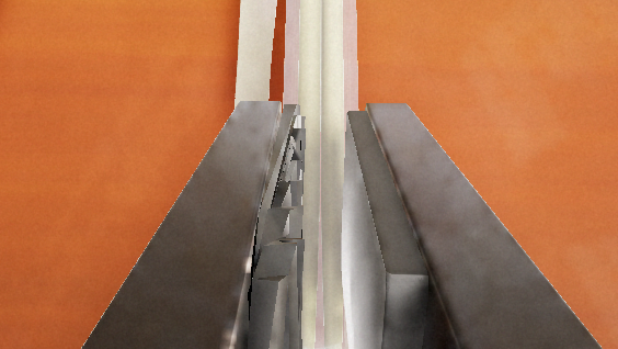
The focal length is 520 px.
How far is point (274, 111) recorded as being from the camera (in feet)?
0.24

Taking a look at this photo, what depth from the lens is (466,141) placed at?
0.413 feet

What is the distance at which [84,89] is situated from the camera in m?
0.13

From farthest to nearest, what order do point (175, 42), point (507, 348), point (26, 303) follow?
1. point (175, 42)
2. point (26, 303)
3. point (507, 348)

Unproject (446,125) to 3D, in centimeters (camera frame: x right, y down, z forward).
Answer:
(3.4, -1.2, 12.7)

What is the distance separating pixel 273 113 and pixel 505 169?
0.07 m

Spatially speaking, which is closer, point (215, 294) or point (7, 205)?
point (215, 294)

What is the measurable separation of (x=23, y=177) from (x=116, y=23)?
0.05 metres

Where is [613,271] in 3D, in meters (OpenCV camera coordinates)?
(0.068, 0.022, 0.116)

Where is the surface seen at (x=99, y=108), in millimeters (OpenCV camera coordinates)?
(-52, -16, 128)

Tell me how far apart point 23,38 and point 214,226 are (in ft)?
0.40

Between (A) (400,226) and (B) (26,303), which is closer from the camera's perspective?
(A) (400,226)

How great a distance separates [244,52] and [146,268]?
9.0cm

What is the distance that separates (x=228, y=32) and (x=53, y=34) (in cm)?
4.6

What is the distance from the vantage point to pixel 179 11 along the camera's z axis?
13.7cm

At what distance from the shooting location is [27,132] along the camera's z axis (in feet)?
0.41

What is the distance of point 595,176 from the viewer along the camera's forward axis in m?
0.12

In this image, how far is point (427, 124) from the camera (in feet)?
0.42

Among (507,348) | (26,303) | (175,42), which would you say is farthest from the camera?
(175,42)

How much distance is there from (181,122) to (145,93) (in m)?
0.01

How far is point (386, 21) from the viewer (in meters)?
0.14

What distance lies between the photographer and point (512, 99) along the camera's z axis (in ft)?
0.42

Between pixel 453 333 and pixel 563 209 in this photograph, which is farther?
pixel 563 209
